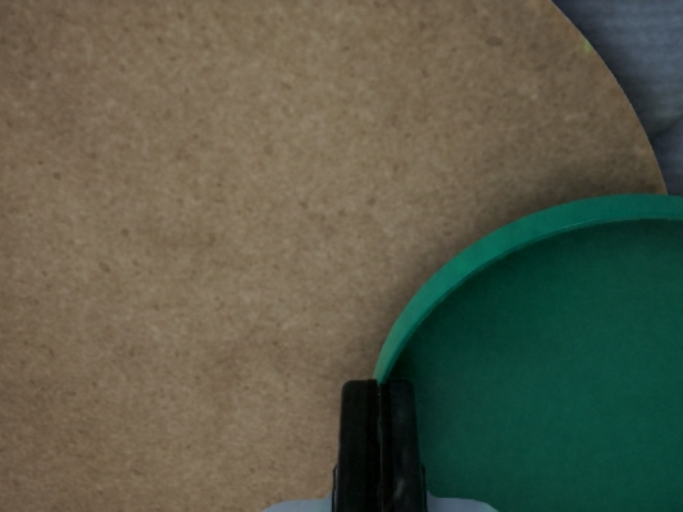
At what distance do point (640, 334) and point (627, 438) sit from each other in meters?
0.024

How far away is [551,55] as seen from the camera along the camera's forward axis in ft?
0.510

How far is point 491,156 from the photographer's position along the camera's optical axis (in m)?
0.164

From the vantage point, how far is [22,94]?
0.530ft

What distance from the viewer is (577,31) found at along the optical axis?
0.155m

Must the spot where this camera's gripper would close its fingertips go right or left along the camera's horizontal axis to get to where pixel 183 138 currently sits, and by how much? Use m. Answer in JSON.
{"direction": "left", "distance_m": 0.035}

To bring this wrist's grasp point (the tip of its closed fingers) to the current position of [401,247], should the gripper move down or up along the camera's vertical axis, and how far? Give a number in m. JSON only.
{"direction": "up", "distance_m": 0.031}

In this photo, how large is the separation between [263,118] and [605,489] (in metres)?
0.097

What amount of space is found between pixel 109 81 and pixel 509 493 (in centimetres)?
10.8

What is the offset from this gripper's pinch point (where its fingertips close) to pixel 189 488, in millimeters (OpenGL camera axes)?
(-40, -22, -36)

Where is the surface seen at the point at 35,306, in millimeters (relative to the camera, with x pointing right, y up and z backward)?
(-61, -10, -181)

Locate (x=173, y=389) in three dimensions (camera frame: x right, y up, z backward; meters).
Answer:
(-0.035, -0.028, -0.189)

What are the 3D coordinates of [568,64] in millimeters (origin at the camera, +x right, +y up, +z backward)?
(39, 33, -156)

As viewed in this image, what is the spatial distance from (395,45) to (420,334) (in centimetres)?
5.0

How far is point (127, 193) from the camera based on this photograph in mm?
170

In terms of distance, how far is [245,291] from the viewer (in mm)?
178

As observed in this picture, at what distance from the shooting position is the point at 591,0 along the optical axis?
159mm

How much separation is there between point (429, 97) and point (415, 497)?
0.069 metres

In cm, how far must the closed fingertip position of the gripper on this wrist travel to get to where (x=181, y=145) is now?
6.1

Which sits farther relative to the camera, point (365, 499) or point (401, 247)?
point (401, 247)

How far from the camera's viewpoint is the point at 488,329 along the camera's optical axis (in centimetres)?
15.9

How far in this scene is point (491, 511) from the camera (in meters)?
0.134

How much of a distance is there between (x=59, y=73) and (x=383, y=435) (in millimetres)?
84
